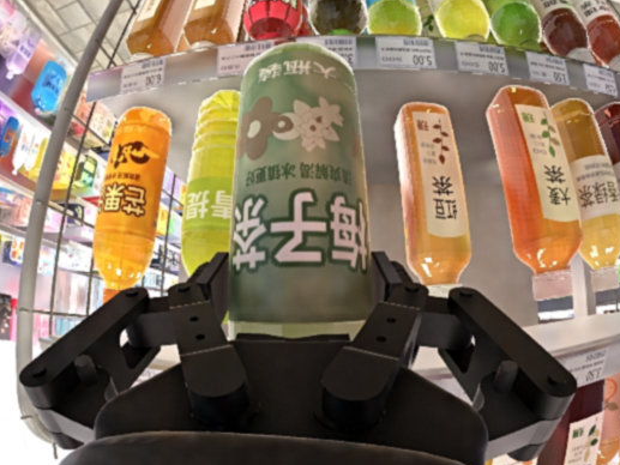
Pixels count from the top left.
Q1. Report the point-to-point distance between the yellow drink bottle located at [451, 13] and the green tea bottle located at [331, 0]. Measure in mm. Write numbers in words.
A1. one hundred thirty-two millimetres

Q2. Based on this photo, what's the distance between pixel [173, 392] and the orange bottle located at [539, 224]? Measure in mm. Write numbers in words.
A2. two hundred sixty-six millimetres

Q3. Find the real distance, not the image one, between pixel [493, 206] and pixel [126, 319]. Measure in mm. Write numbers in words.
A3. five hundred thirty-one millimetres

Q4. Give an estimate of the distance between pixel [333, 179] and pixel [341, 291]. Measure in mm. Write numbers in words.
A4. forty-four millimetres

